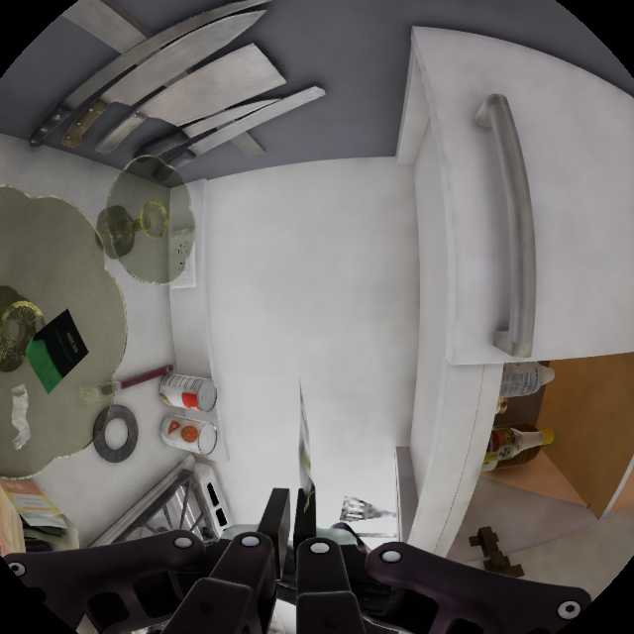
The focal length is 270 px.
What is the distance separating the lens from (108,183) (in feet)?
1.160

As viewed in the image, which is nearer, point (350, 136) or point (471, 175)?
point (471, 175)

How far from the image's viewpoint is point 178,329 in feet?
1.854

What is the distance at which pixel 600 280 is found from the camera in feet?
0.445

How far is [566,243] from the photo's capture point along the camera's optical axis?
141 mm

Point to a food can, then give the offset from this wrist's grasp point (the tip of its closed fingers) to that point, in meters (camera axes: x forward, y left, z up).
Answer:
[176,395], offset (0.408, 0.286, -0.084)

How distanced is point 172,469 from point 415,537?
56.1 cm

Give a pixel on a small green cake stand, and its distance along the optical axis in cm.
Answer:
[145, 231], 34.7 cm

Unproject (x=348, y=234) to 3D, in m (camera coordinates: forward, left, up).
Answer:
(0.489, -0.058, 0.153)

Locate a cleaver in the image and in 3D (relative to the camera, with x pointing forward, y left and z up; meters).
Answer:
(213, 89), at (0.217, 0.117, 0.256)

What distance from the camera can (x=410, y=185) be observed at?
45.4cm

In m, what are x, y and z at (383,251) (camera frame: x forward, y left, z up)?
(0.481, -0.122, 0.121)

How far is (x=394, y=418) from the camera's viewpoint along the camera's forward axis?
51.6 cm

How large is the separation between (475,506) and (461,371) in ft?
1.037

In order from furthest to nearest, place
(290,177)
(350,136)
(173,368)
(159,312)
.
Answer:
1. (173,368)
2. (159,312)
3. (290,177)
4. (350,136)

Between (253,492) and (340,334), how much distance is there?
19.67 inches

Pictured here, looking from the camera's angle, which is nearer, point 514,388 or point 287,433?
point 514,388

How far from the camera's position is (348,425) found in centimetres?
53.7

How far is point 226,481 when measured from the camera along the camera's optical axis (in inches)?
24.76

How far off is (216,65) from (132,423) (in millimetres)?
581
